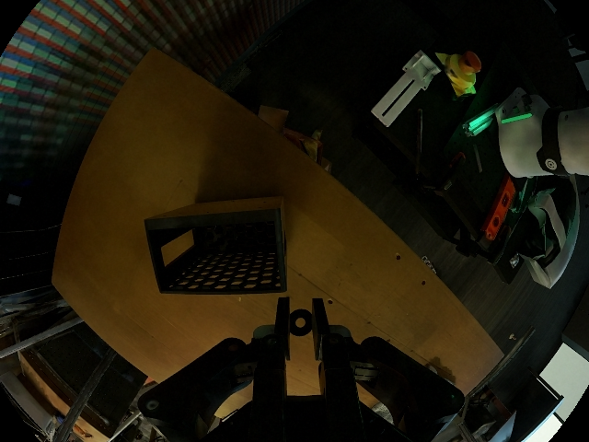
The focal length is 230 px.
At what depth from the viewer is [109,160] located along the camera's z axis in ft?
0.995

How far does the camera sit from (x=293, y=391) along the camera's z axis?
40.0 centimetres

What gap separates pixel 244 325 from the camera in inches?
14.29

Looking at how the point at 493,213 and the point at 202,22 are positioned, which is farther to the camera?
the point at 202,22

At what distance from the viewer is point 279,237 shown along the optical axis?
196mm

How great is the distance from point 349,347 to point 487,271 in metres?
1.933

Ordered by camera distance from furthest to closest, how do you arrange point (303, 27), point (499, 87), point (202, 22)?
point (303, 27) → point (202, 22) → point (499, 87)

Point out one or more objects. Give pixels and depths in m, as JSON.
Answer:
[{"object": "white bracket", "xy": [415, 65], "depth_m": 0.327}, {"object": "large white angular shell", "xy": [557, 233], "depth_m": 0.298}, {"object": "orange spirit level", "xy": [505, 202], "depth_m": 0.359}, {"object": "black basket", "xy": [265, 211], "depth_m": 0.192}, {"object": "pen", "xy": [421, 117], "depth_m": 0.342}, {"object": "emergency stop button", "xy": [461, 72], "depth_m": 0.270}]

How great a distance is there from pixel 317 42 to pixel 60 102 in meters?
1.236

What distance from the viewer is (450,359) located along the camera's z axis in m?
0.406

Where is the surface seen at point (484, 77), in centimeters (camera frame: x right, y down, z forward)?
(42.2, -31.8, 32.1)

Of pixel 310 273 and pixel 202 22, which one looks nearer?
pixel 310 273

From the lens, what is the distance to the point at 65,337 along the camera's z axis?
1.885ft

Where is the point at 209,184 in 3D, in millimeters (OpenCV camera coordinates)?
(-123, -53, 319)

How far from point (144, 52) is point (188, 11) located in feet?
0.592

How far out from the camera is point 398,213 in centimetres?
122.1

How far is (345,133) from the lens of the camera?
3.721 ft

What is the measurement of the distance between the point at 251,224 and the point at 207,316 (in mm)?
185
